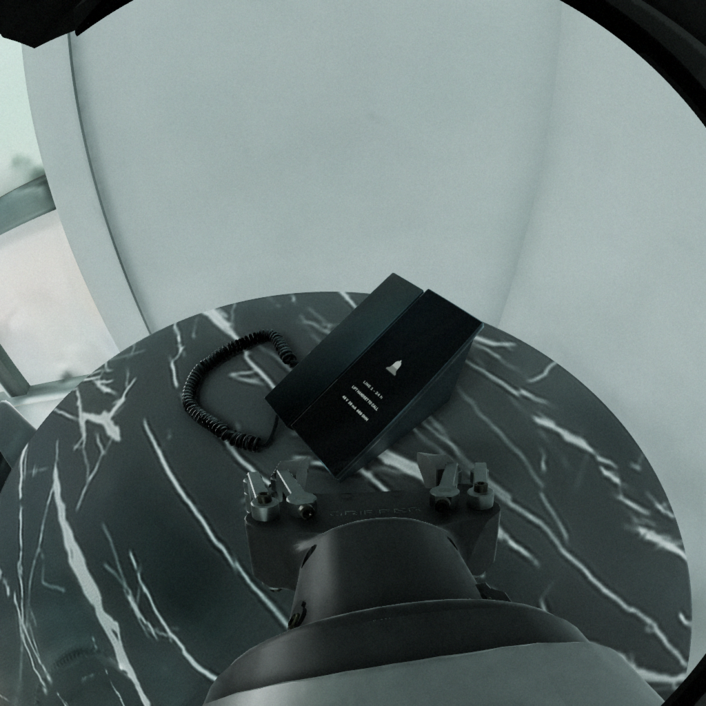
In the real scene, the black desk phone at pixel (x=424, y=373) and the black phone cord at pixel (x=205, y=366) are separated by 10.1 in, point to point.
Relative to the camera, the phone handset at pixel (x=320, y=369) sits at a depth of 13.1 in.
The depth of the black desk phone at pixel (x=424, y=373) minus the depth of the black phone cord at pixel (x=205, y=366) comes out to -3.6 in.
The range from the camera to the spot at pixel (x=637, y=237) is 17.1 in.
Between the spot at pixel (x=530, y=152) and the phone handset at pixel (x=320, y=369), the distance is 27.4 in.
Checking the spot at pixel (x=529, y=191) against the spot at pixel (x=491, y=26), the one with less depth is the spot at pixel (x=491, y=26).
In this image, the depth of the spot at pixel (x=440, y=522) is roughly 4.0 in.
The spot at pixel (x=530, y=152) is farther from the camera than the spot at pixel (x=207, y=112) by 6.2 in.
